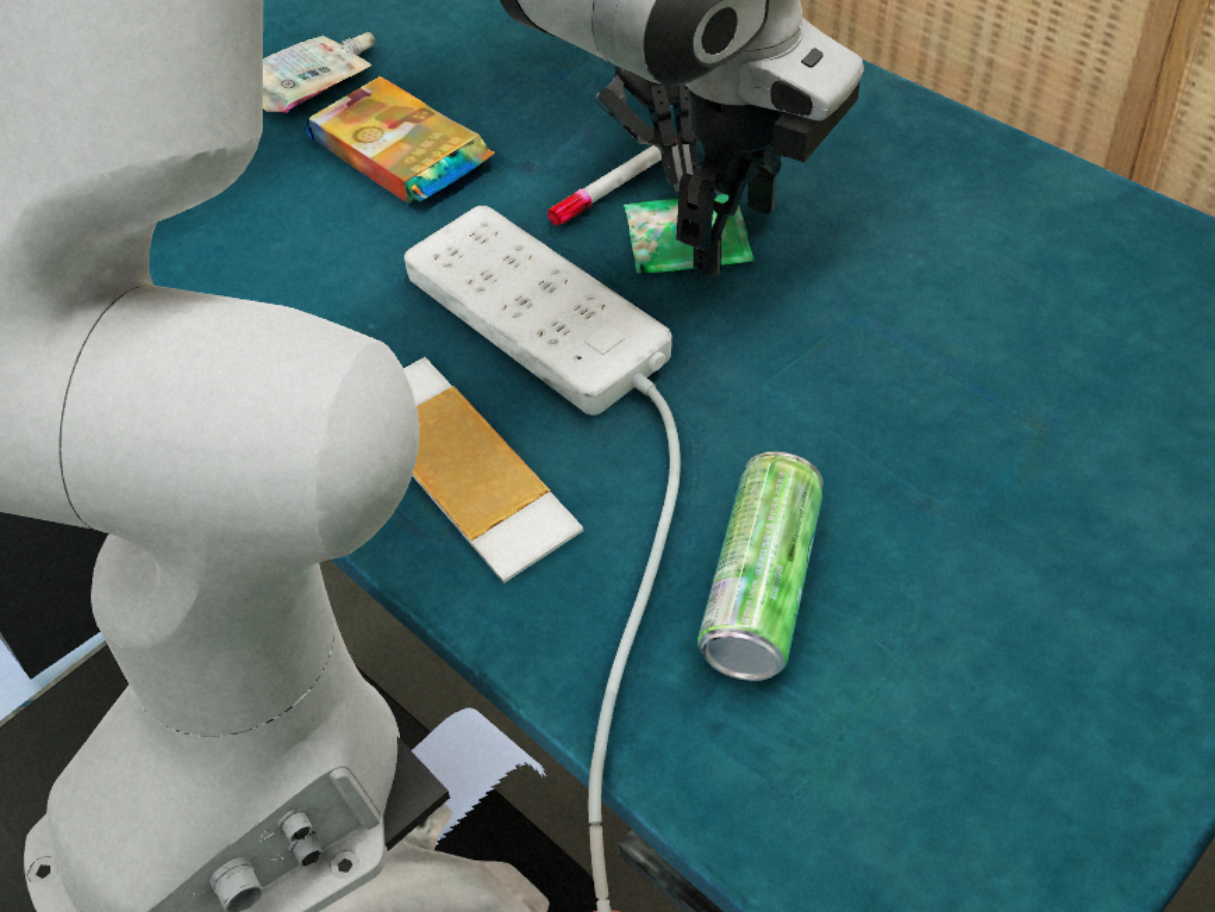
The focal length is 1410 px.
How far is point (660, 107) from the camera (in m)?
1.184
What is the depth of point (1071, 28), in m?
1.529
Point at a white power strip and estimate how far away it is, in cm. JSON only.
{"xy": [562, 322], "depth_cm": 108.1}
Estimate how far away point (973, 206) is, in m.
1.199
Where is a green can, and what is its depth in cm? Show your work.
Position in the image: (741, 649)
Endpoints: (735, 678), (791, 454)
Size in the image = √((791 − 735)² + (678 − 454)²) = 231 px
Actual size ≈ 15.3 cm
Depth = focal length × actual size / size in the image = 1410 × 15.3 / 231 = 93.4 cm
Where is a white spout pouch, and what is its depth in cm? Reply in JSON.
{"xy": [306, 79], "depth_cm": 132.9}
